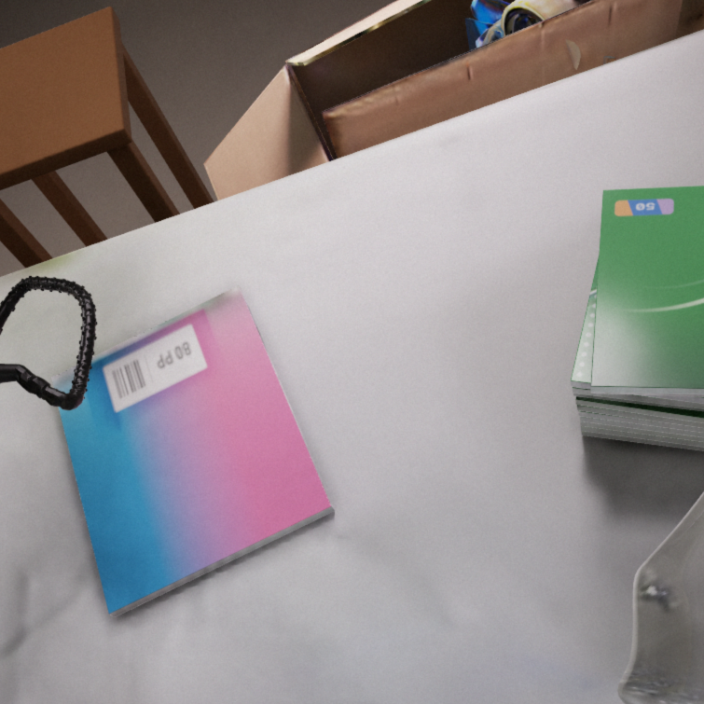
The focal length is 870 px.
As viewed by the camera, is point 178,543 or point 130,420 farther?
point 130,420

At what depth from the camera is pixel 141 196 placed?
1.45m

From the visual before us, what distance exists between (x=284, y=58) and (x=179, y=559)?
1.75m

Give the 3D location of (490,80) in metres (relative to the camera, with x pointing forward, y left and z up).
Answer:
(0.725, -0.111, 0.215)

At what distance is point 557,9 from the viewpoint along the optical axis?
0.72 metres

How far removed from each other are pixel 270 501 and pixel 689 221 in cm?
29.2

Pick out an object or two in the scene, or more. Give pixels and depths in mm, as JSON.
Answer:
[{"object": "stool", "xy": [6, 125], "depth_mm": 1402}, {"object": "green notebook", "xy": [644, 312], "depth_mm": 466}]

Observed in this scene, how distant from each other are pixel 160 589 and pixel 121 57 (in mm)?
1134

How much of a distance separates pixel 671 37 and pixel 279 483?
49.3 cm

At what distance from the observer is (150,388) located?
2.005 ft

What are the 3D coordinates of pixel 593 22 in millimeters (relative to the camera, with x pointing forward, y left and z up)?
(720, -191, 258)

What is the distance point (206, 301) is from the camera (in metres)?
0.64

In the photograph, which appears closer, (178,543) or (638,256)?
(638,256)

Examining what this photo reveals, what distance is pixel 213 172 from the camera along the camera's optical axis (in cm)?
99.9

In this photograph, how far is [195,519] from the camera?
545mm

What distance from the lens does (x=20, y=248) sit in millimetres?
1483

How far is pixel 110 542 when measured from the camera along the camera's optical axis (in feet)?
1.81
